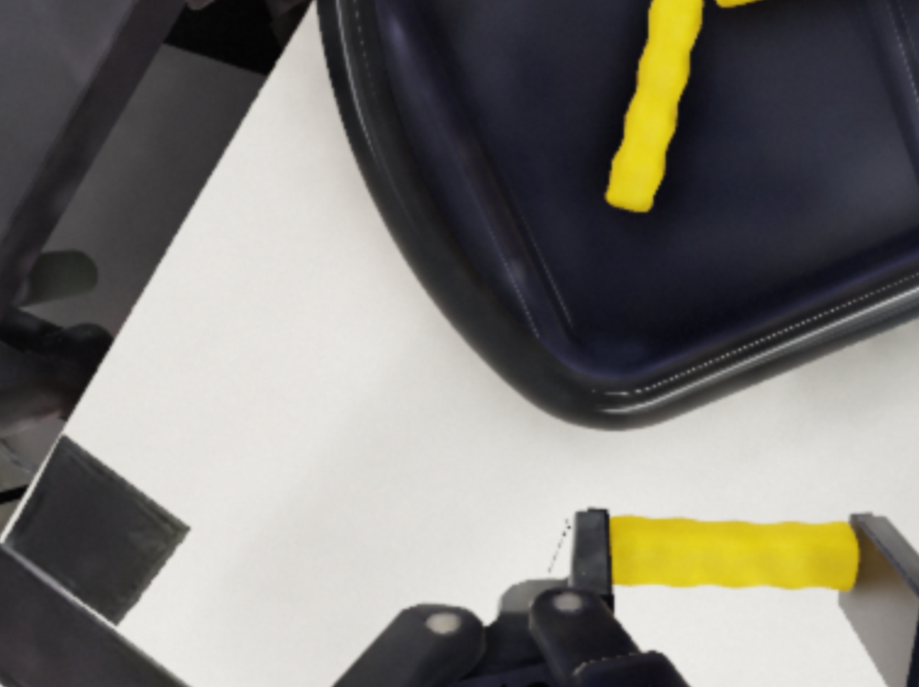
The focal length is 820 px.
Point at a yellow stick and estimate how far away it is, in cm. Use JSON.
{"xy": [661, 559], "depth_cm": 16.1}
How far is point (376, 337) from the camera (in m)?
0.243
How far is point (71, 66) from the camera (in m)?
0.220
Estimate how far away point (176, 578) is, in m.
0.275
